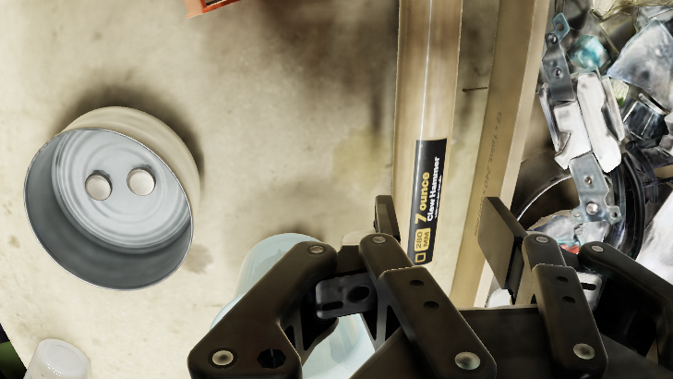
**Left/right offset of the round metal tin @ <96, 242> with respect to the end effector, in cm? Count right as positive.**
-17.7

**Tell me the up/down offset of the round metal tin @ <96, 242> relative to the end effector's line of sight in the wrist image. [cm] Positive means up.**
-2.5

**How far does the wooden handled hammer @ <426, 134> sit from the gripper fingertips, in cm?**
4.0

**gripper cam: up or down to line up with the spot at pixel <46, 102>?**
up

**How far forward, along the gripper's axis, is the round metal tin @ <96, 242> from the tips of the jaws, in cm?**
2.3

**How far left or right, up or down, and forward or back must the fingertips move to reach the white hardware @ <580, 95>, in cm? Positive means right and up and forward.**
6.8, 5.1, 1.8

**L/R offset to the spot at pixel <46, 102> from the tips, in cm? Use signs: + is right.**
-18.3

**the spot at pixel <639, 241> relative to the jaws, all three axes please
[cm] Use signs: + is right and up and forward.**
14.4, -3.7, 3.9

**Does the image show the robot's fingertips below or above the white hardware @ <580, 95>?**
below

